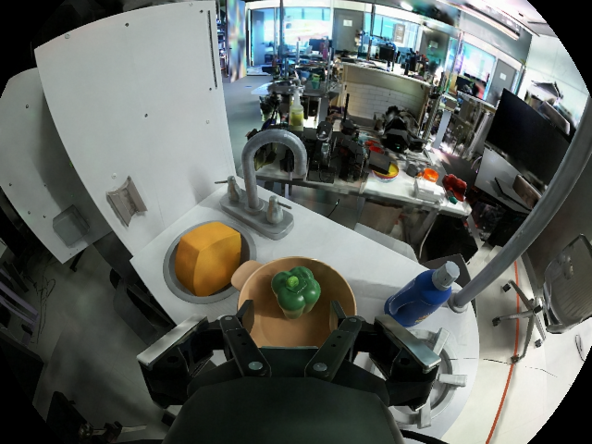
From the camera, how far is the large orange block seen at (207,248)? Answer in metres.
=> About 0.294 metres
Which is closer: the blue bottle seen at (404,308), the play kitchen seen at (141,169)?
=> The blue bottle
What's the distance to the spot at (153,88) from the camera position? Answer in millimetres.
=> About 237 millimetres
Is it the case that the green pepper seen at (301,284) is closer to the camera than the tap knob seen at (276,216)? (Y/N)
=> Y
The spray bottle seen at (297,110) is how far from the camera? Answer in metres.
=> About 1.187 metres
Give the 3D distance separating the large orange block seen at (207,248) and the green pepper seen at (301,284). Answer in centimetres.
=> About 15.7 centimetres
